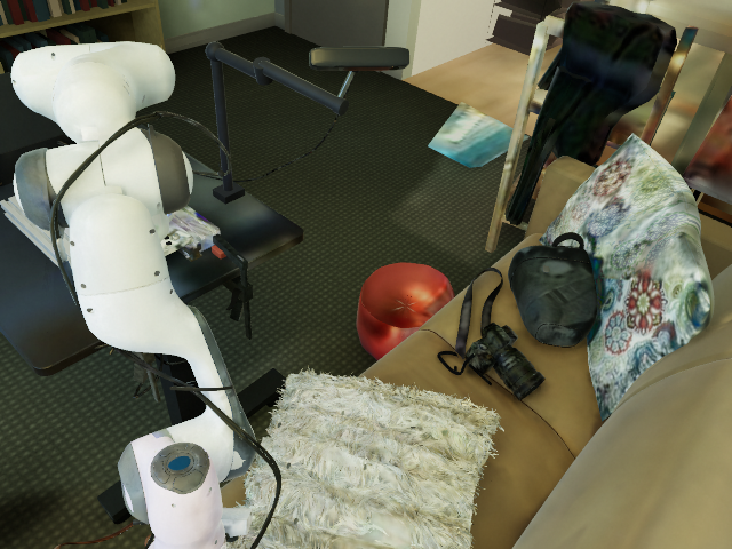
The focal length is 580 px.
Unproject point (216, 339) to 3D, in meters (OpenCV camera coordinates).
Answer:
(-0.524, 0.227, 2.036)

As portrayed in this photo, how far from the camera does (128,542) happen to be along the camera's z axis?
59.04 inches

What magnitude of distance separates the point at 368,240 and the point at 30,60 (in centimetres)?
169.5

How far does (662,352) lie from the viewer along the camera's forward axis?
1.234 meters

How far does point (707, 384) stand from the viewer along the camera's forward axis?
0.964m

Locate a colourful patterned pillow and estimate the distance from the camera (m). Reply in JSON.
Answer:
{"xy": [644, 319], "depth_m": 1.292}

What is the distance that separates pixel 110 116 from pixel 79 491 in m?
1.238

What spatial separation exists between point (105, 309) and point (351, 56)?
0.562 m

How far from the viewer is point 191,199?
141.0 centimetres

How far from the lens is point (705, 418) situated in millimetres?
890

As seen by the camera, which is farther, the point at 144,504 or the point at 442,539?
the point at 442,539

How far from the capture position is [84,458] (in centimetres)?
166.4

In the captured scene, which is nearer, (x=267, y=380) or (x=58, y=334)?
(x=58, y=334)

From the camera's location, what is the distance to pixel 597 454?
40.18 inches

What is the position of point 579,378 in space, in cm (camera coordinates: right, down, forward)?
(53.9, 26.1, 146.6)

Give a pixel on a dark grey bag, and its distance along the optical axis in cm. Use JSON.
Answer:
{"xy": [565, 302], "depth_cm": 145.1}

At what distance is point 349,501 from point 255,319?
119.2 cm

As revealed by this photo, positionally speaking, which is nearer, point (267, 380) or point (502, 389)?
point (502, 389)

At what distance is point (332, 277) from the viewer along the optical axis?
2.325 m
